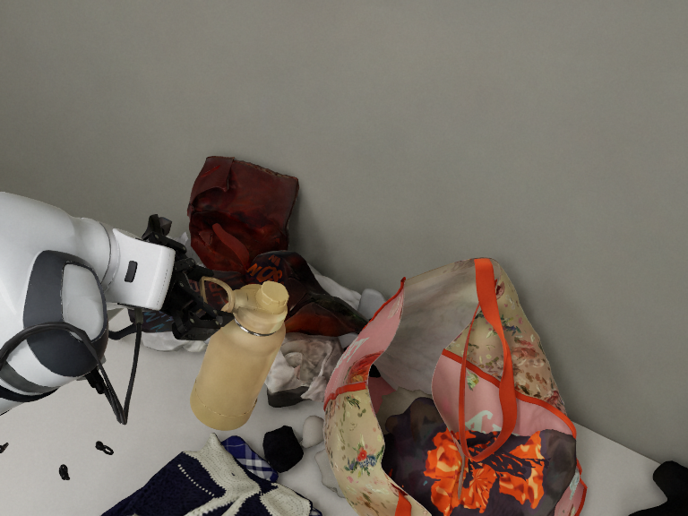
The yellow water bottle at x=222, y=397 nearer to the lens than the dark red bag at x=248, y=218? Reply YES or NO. YES
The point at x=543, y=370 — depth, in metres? 1.09m
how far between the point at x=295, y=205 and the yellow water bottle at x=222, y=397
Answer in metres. 0.54m
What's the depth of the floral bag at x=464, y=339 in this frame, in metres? 1.05m
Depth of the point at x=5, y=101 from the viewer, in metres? 1.73m
